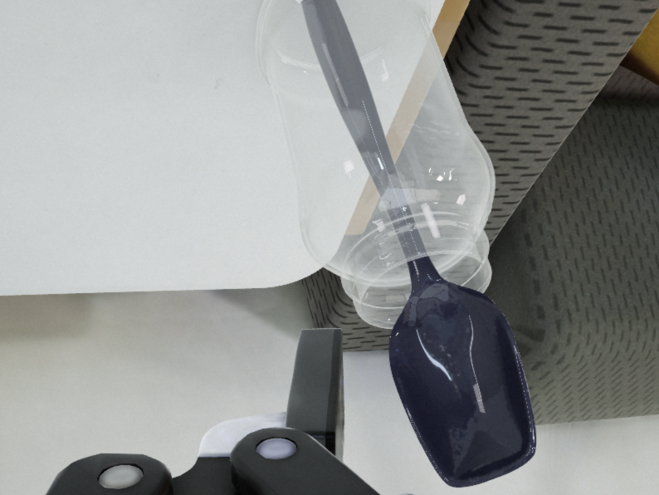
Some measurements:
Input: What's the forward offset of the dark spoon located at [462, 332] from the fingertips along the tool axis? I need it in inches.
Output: 8.2in
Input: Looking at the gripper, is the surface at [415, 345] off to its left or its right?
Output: left
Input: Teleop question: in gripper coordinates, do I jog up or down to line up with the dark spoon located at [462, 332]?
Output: down
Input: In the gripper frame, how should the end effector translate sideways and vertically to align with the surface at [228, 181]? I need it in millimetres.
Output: 120mm to the left and 75mm down
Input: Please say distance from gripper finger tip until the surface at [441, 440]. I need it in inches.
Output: 8.5in
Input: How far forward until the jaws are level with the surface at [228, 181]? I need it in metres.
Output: 0.391m
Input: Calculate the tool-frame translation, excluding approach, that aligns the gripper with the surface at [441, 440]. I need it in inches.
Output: 0.2in to the left and 5.0in down
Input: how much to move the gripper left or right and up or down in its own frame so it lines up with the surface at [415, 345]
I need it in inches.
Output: 0.6in to the left and 3.8in down
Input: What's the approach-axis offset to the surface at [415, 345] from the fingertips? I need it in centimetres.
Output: 20.8cm
